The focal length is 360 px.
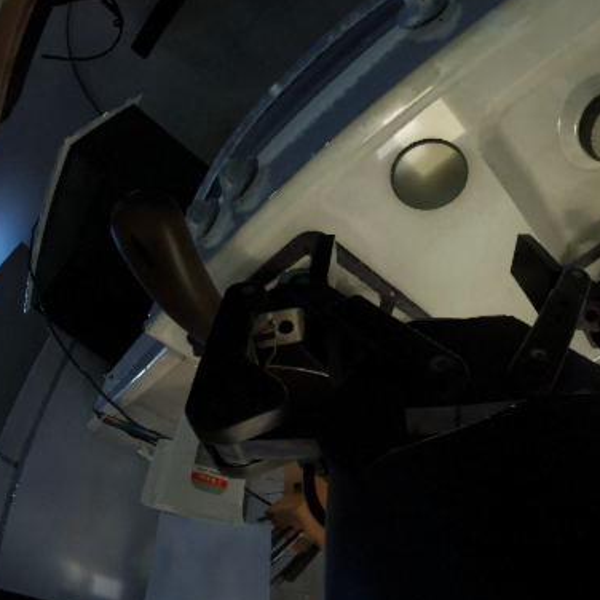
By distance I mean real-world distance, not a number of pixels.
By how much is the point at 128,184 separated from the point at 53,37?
1.083m

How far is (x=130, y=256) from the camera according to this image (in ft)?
0.551

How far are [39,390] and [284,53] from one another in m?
1.309

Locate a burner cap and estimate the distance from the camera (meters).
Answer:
(433, 163), 0.250 meters

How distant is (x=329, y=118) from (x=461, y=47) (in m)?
0.126

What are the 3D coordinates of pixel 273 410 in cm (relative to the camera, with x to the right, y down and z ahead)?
(-0.6, 2.5, 7.8)

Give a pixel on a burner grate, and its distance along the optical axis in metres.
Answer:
(391, 296), 0.361 metres

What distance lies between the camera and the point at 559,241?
1.044ft

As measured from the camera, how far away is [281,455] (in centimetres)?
8.4

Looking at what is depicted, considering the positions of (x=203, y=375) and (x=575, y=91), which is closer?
(x=203, y=375)

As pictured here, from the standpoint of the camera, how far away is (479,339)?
90 millimetres

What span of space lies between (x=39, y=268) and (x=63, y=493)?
0.642 m

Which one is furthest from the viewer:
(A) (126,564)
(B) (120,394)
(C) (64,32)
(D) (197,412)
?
(C) (64,32)

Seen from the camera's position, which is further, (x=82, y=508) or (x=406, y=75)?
(x=82, y=508)

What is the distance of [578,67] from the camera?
0.188m

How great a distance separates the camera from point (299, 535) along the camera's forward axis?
0.605 metres

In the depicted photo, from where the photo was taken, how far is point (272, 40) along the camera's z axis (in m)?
0.909

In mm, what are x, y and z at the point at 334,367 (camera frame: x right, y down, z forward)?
(10, 21, 111)

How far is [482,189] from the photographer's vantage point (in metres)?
0.265
